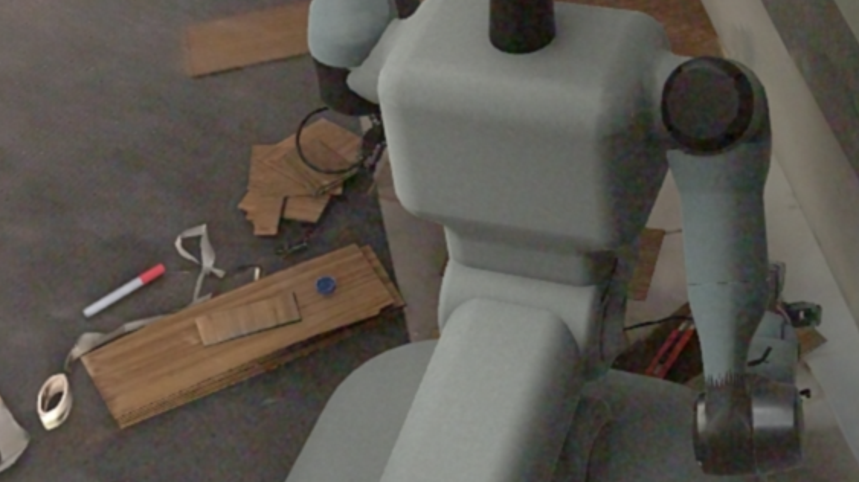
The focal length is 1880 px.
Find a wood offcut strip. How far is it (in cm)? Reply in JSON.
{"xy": [287, 304], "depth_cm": 287.7}
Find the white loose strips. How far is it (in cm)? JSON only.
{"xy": [208, 253], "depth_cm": 302.6}
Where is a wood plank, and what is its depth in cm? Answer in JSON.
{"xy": [232, 34], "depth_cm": 348.1}
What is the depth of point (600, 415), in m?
2.239
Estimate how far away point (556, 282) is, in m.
2.178
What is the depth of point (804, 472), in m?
2.541
